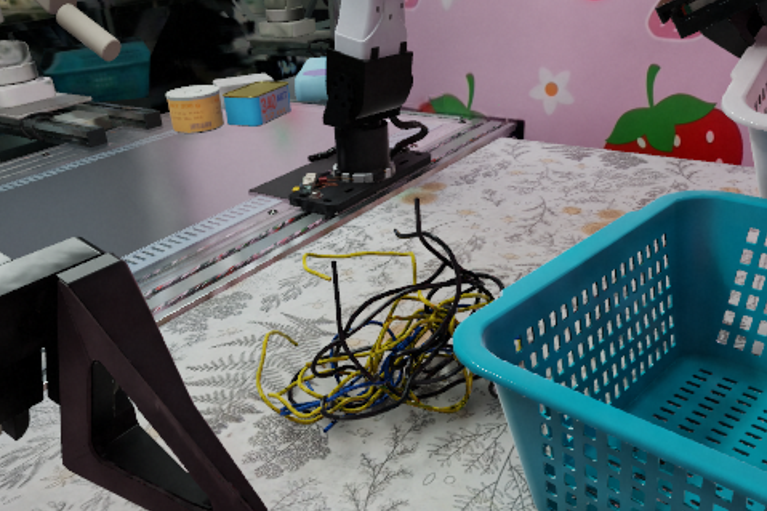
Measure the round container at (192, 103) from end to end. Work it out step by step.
True size ≈ 7.7 cm
Edges: (170, 113), (220, 105)
Size in pixels = √((220 − 170)² + (113 − 105)²) = 51 px
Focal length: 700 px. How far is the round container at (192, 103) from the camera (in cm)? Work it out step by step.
Depth = focal length × true size ÷ size in pixels = 700 × 7.7 ÷ 51 = 105.7 cm
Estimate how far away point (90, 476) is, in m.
0.203
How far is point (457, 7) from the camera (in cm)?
99.4
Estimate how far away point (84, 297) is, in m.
0.173
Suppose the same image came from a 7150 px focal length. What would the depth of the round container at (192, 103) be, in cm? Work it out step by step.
Depth = focal length × true size ÷ size in pixels = 7150 × 7.7 ÷ 51 = 1079.5 cm
